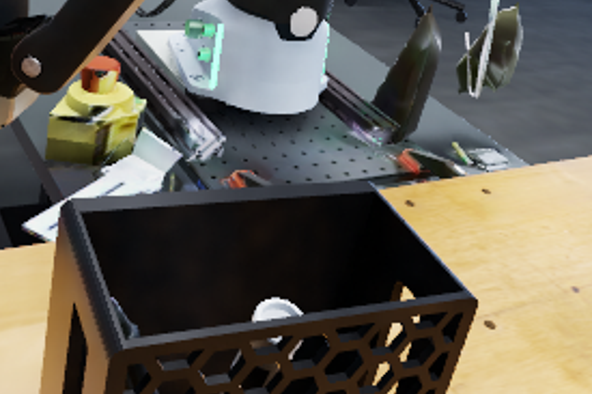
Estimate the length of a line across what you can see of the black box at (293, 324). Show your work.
True span ≈ 15.2 cm
Edges: (47, 324), (470, 324)
Span in the image = 470 - 47 = 423 px
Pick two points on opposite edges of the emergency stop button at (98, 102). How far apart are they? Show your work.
True span ≈ 11.2 cm
Edges: (90, 165), (105, 56)
Span in the image = √((105 - 90)² + (165 - 56)²) = 110 px
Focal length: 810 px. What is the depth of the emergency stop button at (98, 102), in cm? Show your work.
Distance from the camera = focal length · true span / span in the image = 810 · 11.2 / 110 = 82.5 cm
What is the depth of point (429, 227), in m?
0.588
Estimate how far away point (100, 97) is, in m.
0.820
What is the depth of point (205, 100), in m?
0.920
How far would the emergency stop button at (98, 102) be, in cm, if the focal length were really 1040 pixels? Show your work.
Distance from the camera = focal length · true span / span in the image = 1040 · 11.2 / 110 = 105.9 cm
